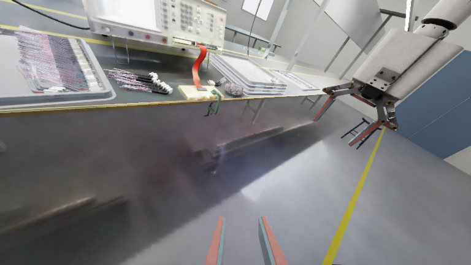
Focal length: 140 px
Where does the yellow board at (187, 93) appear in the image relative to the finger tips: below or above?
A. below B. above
B.
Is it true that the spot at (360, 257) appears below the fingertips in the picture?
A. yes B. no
A.
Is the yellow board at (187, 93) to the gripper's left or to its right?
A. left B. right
A.
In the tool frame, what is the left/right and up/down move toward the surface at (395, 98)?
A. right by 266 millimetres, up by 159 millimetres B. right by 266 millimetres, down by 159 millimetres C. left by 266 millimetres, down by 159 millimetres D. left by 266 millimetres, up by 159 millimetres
A.
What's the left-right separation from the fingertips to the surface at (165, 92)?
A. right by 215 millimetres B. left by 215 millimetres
B.
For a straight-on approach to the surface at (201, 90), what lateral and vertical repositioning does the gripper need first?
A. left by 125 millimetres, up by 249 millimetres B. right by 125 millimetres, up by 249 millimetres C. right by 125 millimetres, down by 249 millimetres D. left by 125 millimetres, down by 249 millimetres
A.
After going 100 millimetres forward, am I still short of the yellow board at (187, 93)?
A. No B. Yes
B.
